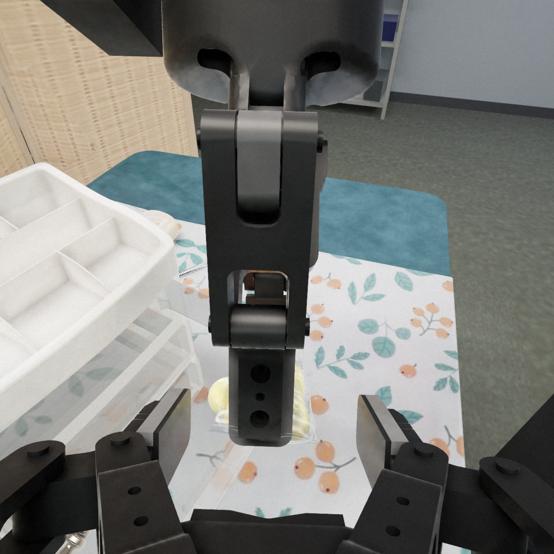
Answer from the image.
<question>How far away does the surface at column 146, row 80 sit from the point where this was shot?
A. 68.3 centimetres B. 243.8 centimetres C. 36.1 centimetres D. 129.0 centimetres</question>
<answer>D</answer>
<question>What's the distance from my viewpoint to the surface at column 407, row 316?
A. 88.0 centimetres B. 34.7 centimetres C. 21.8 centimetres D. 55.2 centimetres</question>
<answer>D</answer>
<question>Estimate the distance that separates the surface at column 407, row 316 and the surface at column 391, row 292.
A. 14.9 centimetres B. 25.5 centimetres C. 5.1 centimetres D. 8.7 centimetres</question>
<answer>C</answer>
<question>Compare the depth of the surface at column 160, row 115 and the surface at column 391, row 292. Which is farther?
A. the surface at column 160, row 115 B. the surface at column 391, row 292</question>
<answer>A</answer>
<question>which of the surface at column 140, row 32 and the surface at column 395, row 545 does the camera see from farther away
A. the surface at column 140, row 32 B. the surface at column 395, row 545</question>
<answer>A</answer>
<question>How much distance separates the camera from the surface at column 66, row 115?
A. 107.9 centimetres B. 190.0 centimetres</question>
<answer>A</answer>
